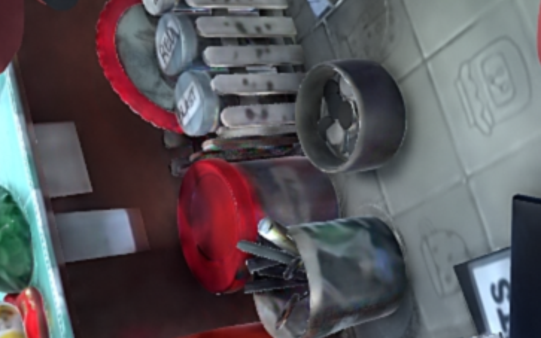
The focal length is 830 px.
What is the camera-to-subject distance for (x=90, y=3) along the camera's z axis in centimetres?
86.8

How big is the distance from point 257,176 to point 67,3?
0.218 meters

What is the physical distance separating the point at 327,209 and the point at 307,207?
0.82 inches

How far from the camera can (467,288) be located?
0.619 meters

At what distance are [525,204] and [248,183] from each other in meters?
0.251

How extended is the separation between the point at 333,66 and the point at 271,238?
0.483 feet

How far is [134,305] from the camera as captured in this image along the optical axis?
0.762 metres

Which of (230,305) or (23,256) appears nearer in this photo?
(23,256)

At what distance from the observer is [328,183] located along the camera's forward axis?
0.753 meters

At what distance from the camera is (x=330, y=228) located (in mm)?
678

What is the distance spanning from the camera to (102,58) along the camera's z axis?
29.97 inches

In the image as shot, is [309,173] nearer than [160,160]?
Yes

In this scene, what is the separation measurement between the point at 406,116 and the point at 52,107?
347mm

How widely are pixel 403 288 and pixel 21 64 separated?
16.56 inches

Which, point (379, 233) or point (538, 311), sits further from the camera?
point (379, 233)

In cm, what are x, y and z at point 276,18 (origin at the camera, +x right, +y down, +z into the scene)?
(0.6, -14.1, 78.2)

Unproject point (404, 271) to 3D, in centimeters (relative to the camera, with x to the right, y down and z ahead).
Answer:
(11.1, 8.5, 68.3)

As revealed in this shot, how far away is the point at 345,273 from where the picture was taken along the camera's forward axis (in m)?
0.652

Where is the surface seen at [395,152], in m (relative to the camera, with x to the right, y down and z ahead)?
(0.102, -0.013, 0.676)

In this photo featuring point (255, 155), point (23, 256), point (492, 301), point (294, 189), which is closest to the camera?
point (492, 301)

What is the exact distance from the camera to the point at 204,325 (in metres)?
0.787

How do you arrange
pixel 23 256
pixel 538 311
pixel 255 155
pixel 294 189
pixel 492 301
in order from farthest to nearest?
1. pixel 255 155
2. pixel 294 189
3. pixel 23 256
4. pixel 492 301
5. pixel 538 311

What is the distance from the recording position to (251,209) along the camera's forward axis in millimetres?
699
